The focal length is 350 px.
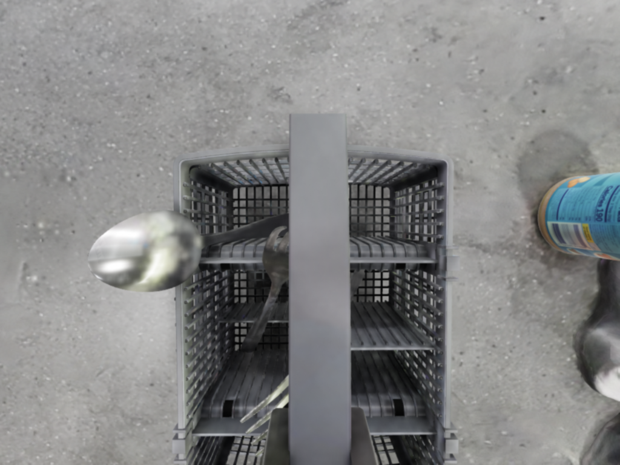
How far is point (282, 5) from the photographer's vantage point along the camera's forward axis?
1.050 feet

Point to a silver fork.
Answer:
(273, 267)

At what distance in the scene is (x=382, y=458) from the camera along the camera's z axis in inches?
13.93

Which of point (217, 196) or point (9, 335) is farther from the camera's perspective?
point (9, 335)

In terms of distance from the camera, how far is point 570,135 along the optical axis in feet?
1.11

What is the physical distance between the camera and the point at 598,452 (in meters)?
0.35

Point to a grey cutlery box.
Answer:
(374, 346)

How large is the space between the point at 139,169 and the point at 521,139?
363mm

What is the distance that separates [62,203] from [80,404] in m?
0.19

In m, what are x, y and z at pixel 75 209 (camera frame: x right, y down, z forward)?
(-0.217, -0.022, 0.325)

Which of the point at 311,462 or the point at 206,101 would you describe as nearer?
the point at 311,462

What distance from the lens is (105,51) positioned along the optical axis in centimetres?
31.7

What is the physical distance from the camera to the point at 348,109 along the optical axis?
0.33m

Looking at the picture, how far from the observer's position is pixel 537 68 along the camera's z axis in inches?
13.13

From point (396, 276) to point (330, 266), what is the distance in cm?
19.7

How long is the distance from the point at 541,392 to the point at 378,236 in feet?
0.81

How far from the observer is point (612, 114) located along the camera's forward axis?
1.114 feet

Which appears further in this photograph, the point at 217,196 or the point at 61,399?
the point at 61,399

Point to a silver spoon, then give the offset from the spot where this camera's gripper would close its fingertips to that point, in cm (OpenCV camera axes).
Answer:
(133,253), offset (-8.2, -5.8, 4.1)

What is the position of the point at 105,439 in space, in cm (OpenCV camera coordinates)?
(-19.9, 20.1, 34.1)
